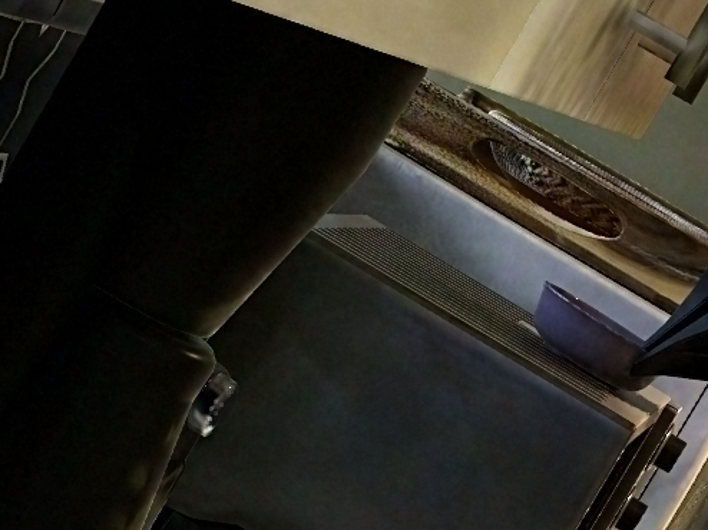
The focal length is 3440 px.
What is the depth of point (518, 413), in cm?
243.4
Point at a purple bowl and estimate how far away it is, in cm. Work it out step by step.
Pixel: (562, 331)
Opposite edges: (536, 306), (651, 380)
Size in pixels = sqrt((651 - 536)^2 + (380 - 306)^2) = 137 px
Physical size: about 10.3 cm
Distance = focal length * physical size / size in pixels = 3440 * 10.3 / 137 = 258.6 cm
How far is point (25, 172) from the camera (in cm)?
187.0
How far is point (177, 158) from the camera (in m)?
1.850
